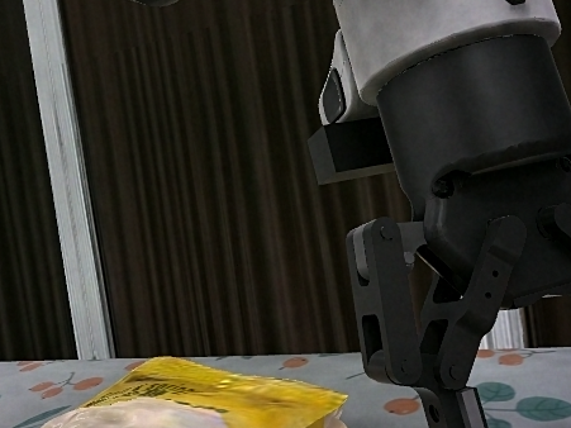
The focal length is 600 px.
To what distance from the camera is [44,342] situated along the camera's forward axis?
892 mm

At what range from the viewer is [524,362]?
462 mm

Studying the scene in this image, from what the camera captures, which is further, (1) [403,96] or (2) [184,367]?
(2) [184,367]

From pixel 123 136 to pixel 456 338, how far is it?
0.68 metres

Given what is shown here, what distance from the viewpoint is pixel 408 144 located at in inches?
9.49

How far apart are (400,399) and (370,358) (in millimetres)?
223

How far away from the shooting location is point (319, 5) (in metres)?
0.69

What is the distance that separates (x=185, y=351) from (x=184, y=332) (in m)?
0.03

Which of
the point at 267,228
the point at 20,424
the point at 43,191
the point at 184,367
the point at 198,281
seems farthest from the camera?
the point at 43,191

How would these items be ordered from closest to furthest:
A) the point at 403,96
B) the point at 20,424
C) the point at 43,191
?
the point at 403,96, the point at 20,424, the point at 43,191

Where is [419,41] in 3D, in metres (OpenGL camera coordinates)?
(0.051, 0.066, -0.224)

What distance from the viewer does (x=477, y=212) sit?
0.24 meters

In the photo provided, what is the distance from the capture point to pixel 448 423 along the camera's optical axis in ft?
0.72

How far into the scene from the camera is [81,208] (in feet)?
2.79

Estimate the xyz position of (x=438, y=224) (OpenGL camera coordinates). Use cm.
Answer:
(5.9, -0.4, -23.0)

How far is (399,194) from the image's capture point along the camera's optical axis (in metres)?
0.69

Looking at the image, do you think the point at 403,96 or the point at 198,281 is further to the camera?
the point at 198,281

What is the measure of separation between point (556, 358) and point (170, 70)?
1.850 ft

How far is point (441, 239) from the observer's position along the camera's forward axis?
0.23m

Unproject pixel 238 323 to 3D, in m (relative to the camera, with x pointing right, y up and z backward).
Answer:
(-0.062, -0.143, -0.795)

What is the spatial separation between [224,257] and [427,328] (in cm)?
56.5

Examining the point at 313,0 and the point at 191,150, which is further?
the point at 191,150

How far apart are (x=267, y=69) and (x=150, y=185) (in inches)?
9.21
